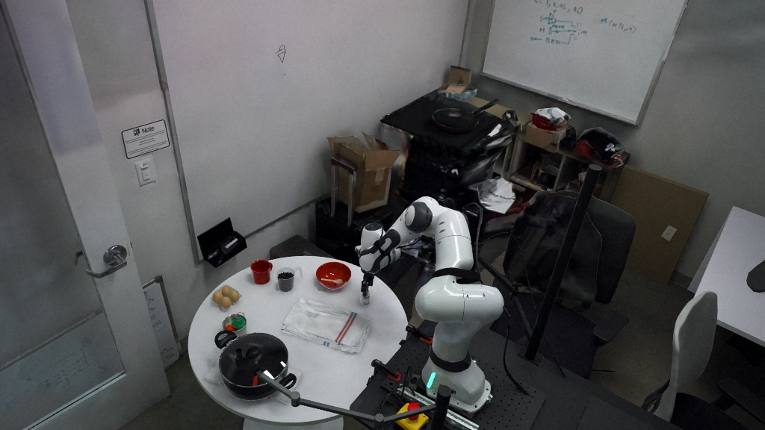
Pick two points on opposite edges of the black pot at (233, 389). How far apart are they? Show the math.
True size ≈ 16.8 cm
Opposite edges: (224, 385), (271, 395)
Size in pixels = √((271 - 224)² + (395 - 385)²) = 48 px
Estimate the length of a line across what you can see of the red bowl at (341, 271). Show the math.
True size ≈ 15.9 cm
Opposite edges: (316, 275), (350, 275)
Size in pixels = 350 - 316 = 34 px
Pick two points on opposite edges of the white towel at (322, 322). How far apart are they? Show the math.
True size ≈ 35.1 cm
Opposite edges: (289, 311), (366, 336)
Size in pixels = √((366 - 289)² + (336 - 311)²) = 81 px
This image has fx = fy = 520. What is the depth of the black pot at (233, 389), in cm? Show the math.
Depth = focal length · true size / size in pixels = 520 · 16.8 / 48 = 182.0 cm
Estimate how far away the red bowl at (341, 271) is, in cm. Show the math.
Depth = focal length · true size / size in pixels = 520 · 15.9 / 34 = 243.2 cm
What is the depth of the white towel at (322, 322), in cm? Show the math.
Depth = focal length · true size / size in pixels = 520 · 35.1 / 81 = 225.3 cm
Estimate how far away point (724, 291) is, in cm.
252.8
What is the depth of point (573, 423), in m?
1.626
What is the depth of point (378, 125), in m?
3.421
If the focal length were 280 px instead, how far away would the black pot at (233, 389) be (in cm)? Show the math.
Depth = focal length · true size / size in pixels = 280 · 16.8 / 48 = 98.0 cm
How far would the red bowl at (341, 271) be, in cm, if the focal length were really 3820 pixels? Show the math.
Depth = focal length · true size / size in pixels = 3820 · 15.9 / 34 = 1786.4 cm
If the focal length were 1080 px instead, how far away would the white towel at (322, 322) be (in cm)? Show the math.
Depth = focal length · true size / size in pixels = 1080 · 35.1 / 81 = 468.0 cm
